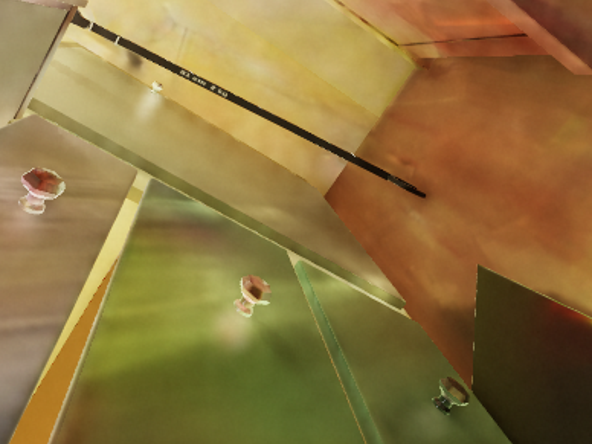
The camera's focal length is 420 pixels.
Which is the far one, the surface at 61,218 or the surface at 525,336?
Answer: the surface at 525,336
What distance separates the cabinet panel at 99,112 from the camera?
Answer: 58.5cm
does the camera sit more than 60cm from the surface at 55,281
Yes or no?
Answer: no
